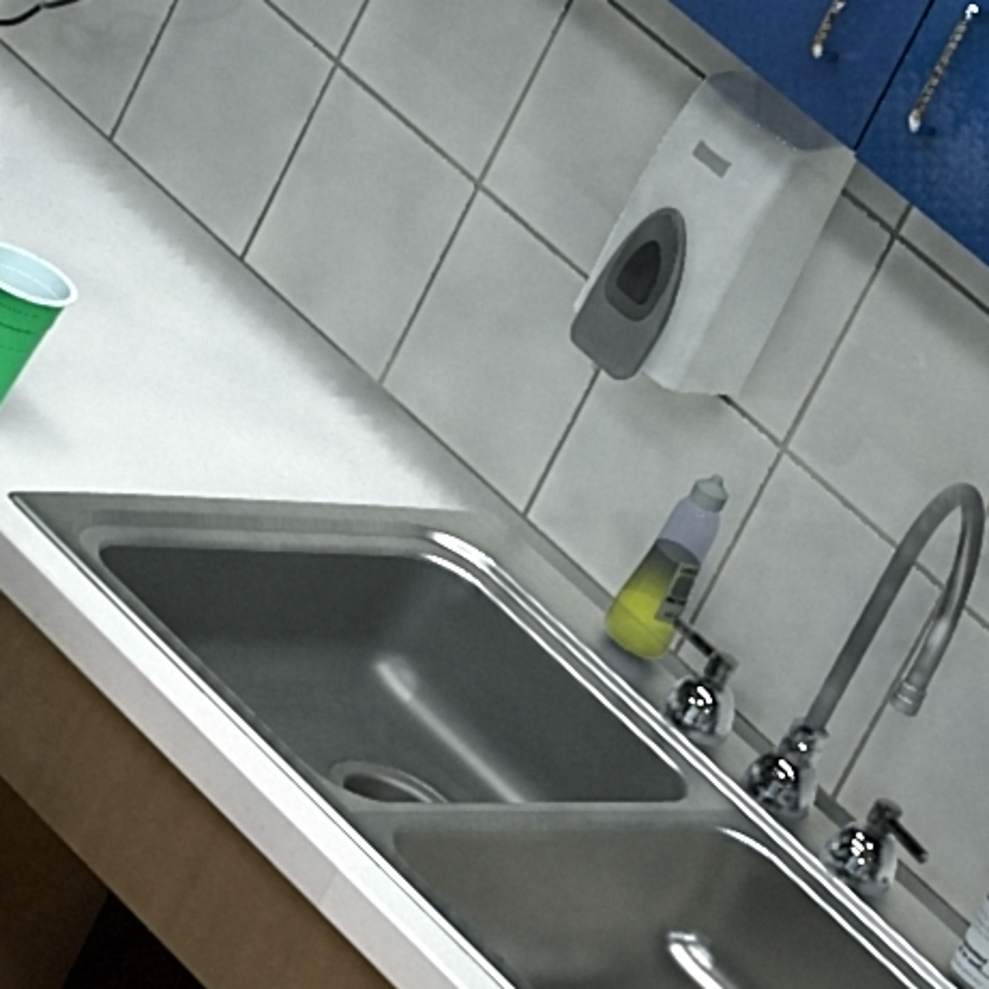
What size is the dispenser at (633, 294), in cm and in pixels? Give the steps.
Actual span ≈ 14.9 cm
Edges: (595, 370), (676, 210)
Span in pixels = √((676 - 595)² + (370 - 210)²) = 179 px
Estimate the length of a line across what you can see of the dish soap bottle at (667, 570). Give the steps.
Actual span ≈ 13.2 cm
Edges: (628, 649), (699, 506)
Span in pixels = √((699 - 628)² + (649 - 506)²) = 160 px
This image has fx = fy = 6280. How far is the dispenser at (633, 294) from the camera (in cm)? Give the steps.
Distance from the camera = focal length · actual span / span in pixels = 6280 · 14.9 / 179 = 522.7 cm
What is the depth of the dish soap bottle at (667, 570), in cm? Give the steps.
Distance from the camera = focal length · actual span / span in pixels = 6280 · 13.2 / 160 = 518.1 cm
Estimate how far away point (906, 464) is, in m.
4.949
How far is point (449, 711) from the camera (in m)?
5.072
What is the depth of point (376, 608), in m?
5.081
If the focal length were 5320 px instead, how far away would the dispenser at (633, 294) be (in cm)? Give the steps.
Distance from the camera = focal length · actual span / span in pixels = 5320 · 14.9 / 179 = 442.8 cm
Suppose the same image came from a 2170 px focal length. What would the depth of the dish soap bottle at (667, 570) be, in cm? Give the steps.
Distance from the camera = focal length · actual span / span in pixels = 2170 · 13.2 / 160 = 179.0 cm
